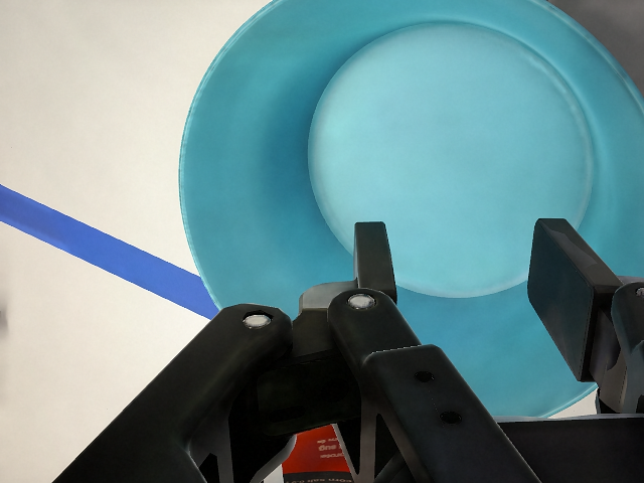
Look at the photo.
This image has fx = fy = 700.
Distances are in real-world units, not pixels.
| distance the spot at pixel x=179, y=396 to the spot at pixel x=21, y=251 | 35.2 cm |
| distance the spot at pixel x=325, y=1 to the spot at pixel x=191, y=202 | 9.4 cm |
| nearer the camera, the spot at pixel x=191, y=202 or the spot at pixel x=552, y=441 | the spot at pixel x=552, y=441 |
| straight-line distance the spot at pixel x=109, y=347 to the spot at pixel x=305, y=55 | 23.6 cm |
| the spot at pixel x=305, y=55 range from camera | 26.8 cm |
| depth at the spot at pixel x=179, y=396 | 9.9 cm |
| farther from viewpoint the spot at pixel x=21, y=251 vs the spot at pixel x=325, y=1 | the spot at pixel x=21, y=251 |
